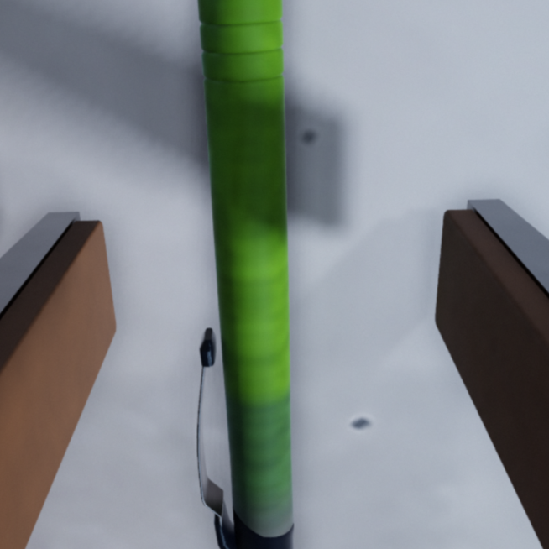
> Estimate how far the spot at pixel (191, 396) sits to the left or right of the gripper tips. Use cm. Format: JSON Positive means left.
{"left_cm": 1.2}
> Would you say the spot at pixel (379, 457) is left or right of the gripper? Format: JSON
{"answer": "right"}
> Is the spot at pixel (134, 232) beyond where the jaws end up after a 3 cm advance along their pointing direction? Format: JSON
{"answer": false}
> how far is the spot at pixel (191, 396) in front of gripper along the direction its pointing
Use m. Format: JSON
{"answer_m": 0.012}
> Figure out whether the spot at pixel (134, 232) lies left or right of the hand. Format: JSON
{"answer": "left"}
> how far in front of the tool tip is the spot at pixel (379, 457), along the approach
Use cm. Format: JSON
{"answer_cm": 1.2}
